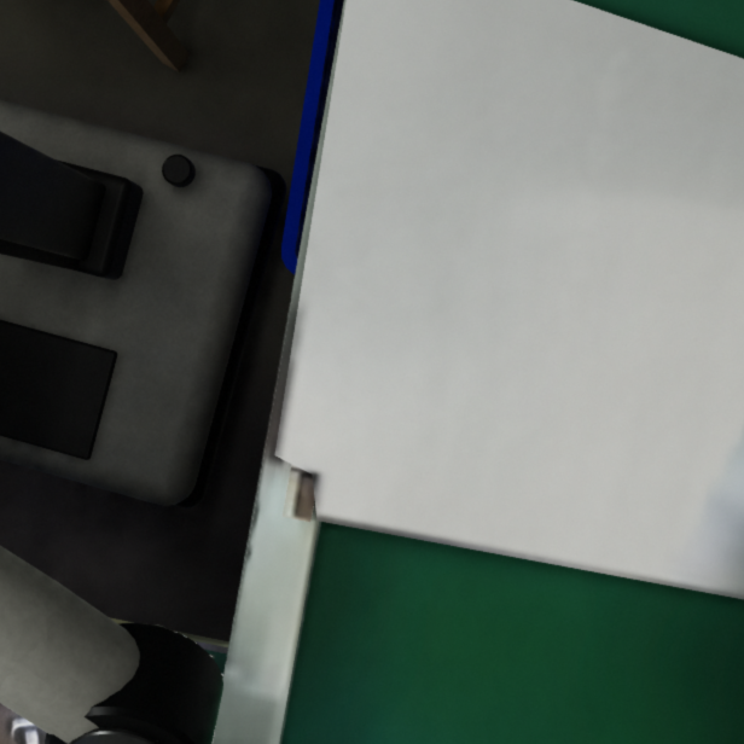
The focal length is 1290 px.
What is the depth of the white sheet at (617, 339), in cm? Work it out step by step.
True size ≈ 44.7 cm
Edges: (575, 568), (674, 35)
Size in pixels = √((674 - 575)² + (568 - 35)²) = 542 px
Depth = focal length · true size / size in pixels = 1290 · 44.7 / 542 = 106.4 cm
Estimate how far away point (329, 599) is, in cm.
110.4
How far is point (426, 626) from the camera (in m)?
1.096
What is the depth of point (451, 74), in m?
1.072
